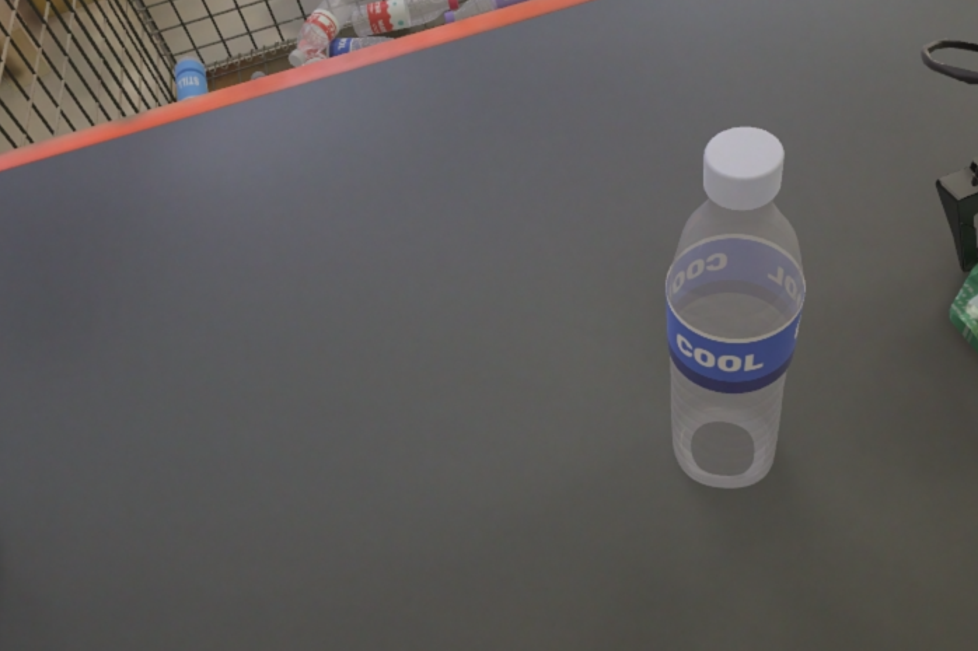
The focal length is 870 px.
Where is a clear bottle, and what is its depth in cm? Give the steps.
Location: (733, 289)
Endpoints: (666, 308), (802, 308)
Size in the image = 802 - 666 = 136 px
True size ≈ 6.0 cm
Distance from the camera = focal length × true size / size in the image = 870 × 6.0 / 136 = 38.4 cm
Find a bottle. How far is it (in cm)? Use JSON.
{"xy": [311, 31], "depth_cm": 171.5}
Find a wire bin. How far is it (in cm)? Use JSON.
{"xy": [279, 56], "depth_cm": 187.4}
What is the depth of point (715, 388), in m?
0.419
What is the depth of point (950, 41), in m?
0.510
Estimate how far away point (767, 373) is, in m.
0.408
